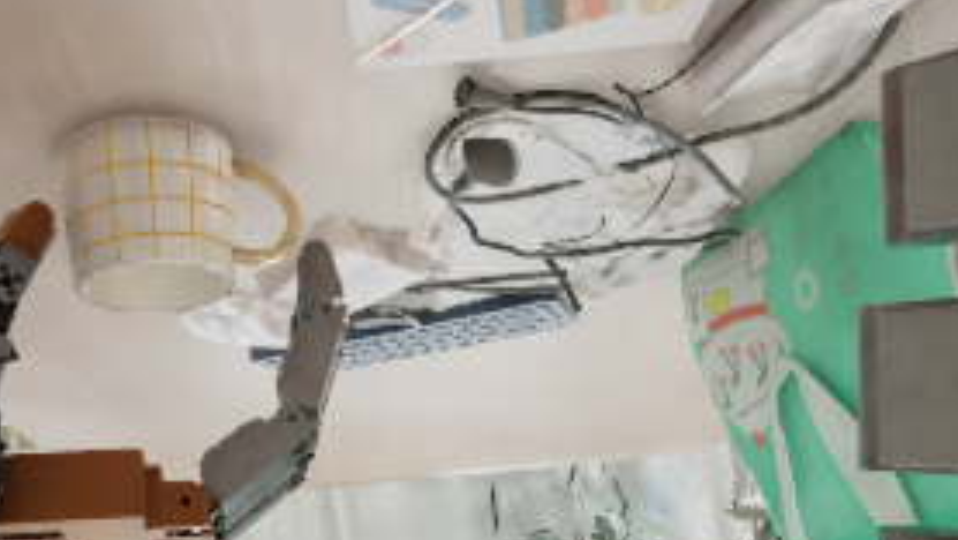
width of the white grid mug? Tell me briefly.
The real-world width of the white grid mug is close to 11.5 cm.
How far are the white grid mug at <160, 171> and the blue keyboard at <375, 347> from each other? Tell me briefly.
From the white grid mug at <160, 171> to the blue keyboard at <375, 347> it is 43.7 cm.
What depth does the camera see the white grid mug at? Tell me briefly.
The camera sees the white grid mug at a depth of 53.7 cm.
